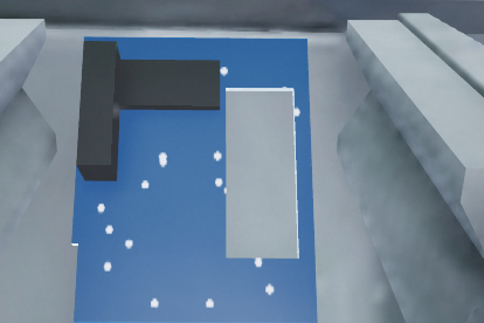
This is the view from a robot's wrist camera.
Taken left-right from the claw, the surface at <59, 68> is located 0.02 m to the left.
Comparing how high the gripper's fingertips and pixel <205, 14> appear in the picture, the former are lower.
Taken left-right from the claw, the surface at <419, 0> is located 0.04 m to the right.
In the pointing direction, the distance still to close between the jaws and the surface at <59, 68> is 0.01 m.
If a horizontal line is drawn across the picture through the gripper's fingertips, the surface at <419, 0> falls above it.
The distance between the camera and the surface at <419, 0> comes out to 0.11 m.
